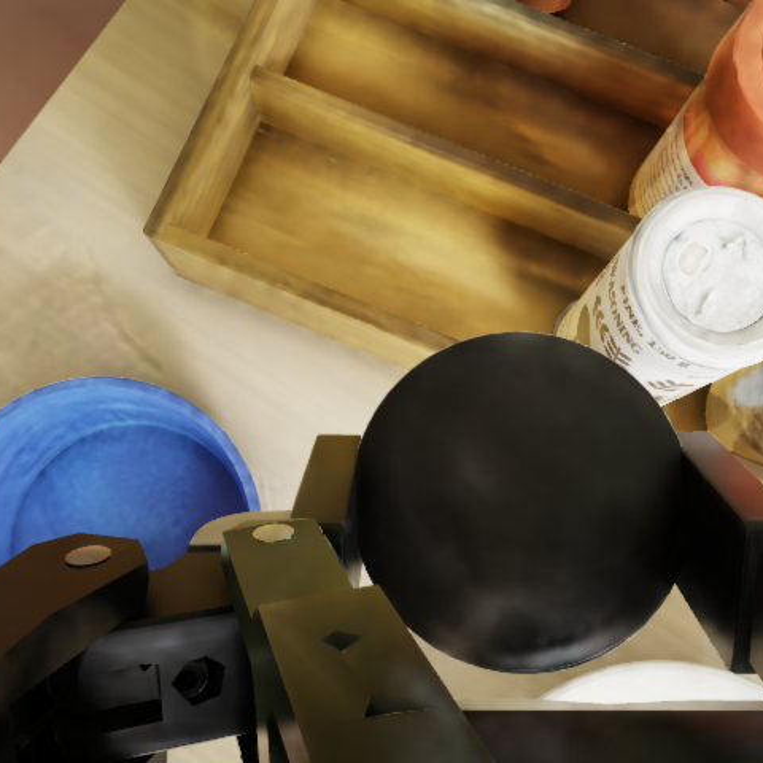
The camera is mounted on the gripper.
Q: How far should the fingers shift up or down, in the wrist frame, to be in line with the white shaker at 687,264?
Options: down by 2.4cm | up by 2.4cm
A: up by 2.4cm
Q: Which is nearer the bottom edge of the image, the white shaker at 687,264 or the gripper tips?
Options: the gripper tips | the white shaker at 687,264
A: the gripper tips
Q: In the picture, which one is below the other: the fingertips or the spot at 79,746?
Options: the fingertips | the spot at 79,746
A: the spot at 79,746
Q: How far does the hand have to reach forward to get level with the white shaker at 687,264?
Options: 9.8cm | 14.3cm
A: 9.8cm
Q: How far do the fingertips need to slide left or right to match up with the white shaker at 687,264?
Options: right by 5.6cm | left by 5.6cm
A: right by 5.6cm
